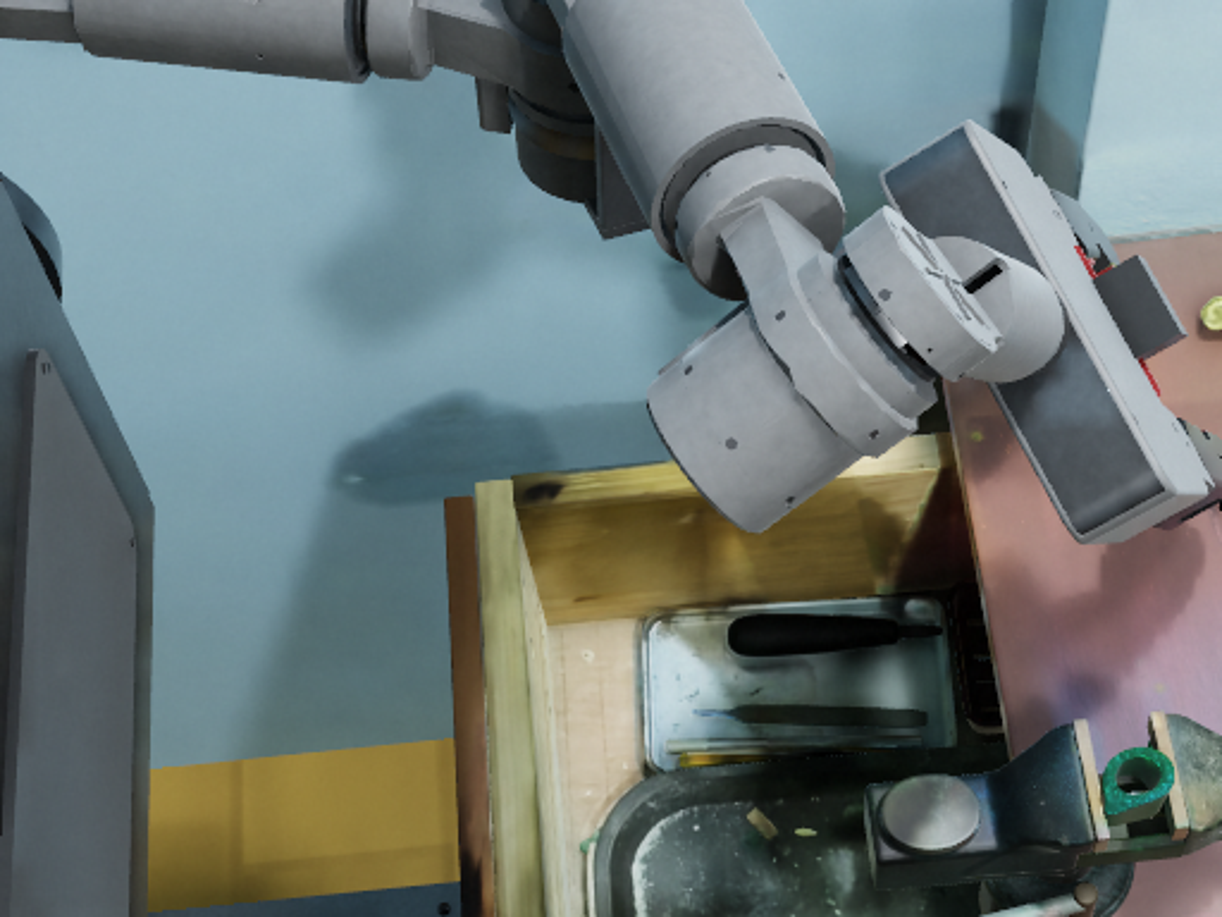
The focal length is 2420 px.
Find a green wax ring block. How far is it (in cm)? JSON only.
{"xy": [1111, 796], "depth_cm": 110.2}
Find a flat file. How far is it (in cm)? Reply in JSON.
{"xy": [872, 715], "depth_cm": 145.9}
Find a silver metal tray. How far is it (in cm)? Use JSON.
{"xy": [922, 674], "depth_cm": 147.3}
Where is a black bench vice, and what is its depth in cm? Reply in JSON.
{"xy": [948, 829], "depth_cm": 113.2}
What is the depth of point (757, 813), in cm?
143.1
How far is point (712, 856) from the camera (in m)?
1.424
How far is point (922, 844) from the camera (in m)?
1.130
